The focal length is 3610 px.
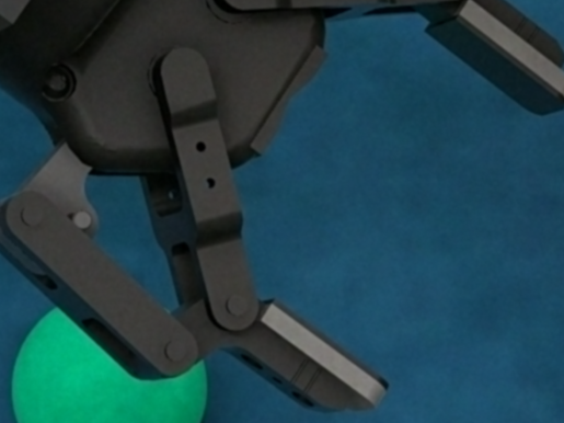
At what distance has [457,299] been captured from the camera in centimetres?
105.4

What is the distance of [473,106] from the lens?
3.546ft

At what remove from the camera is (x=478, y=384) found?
3.417 ft

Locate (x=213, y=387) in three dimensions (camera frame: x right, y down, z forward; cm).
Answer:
(-2.0, 5.1, 105.0)

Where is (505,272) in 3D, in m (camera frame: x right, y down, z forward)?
(0.065, 0.018, 1.056)

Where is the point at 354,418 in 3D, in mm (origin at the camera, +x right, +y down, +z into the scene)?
(21, 59, 1041)

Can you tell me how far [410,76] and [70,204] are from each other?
0.782ft

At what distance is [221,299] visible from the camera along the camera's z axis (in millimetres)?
873

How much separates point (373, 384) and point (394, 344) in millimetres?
165

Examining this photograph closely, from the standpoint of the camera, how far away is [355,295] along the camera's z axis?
41.65 inches

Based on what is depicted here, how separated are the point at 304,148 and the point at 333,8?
0.577 feet

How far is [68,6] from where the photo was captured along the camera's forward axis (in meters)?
0.847

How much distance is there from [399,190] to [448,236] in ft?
0.070

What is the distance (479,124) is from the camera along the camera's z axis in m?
1.078

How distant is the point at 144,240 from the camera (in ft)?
3.520

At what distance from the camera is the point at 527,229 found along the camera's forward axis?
106.1cm

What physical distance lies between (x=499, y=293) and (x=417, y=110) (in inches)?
2.58

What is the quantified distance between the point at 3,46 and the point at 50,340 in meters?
0.167
